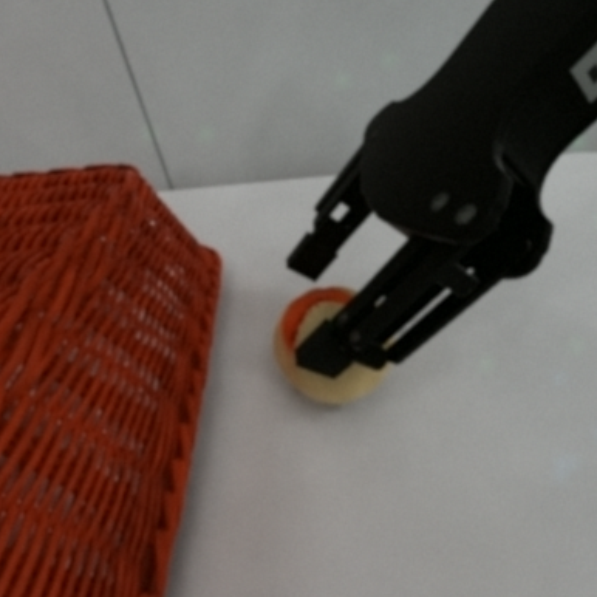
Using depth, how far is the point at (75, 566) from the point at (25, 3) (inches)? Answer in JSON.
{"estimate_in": 16.9}
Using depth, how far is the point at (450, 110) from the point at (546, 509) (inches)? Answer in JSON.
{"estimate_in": 5.9}
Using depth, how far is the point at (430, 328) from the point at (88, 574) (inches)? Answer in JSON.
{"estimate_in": 4.7}
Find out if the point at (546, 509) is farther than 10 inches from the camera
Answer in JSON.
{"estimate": false}
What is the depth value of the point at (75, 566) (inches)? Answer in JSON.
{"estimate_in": 3.3}
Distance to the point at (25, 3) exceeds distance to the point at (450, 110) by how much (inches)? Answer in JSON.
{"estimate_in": 7.7}
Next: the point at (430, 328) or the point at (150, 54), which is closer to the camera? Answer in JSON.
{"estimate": "point at (430, 328)"}
